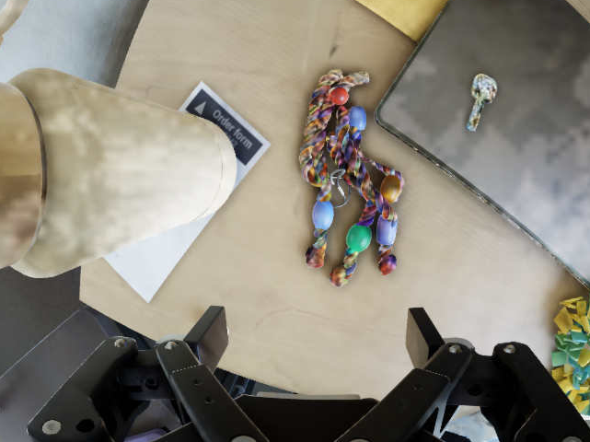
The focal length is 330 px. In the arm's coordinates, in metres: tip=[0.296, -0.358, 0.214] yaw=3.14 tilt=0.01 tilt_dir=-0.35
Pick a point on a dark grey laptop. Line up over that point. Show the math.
Dark grey laptop: at (531, 157)
Going straight down, the gripper lands at: (323, 252)
Gap right in the image: about 0.194 m
Gap up in the image: about 0.084 m
Image right, in the arm's axes = (cos(yaw), sin(yaw)) = (cos(3.14), sin(3.14)) = (-1.000, 0.002)
Image up, in the arm's axes = (-sin(yaw), cos(yaw)) = (-0.002, -1.000)
Move = gap right * image right + gap up * image up = 0.194 * (-1.000, 0.002) + 0.084 * (-0.002, -1.000) = (-0.194, -0.084) m
Goal = tip + move = (0.296, -0.358) + (-0.194, -0.084) = (0.102, -0.442) m
Length of the move = sqrt((-0.194)^2 + (-0.084)^2) = 0.211 m
Lined up before the move (within 0.02 m)? 0.211 >= 0.02, so no
